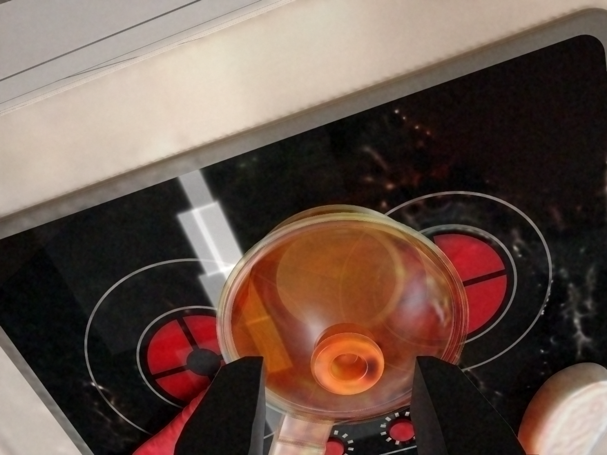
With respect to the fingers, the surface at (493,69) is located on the right.
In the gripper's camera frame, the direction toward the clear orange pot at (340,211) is up.
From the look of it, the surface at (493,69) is 17.4 cm from the camera.
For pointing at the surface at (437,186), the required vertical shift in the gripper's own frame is up.
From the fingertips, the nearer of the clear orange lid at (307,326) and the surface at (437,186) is the clear orange lid at (307,326).
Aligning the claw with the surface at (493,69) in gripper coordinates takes 5.7 cm right and 8.2 cm up.
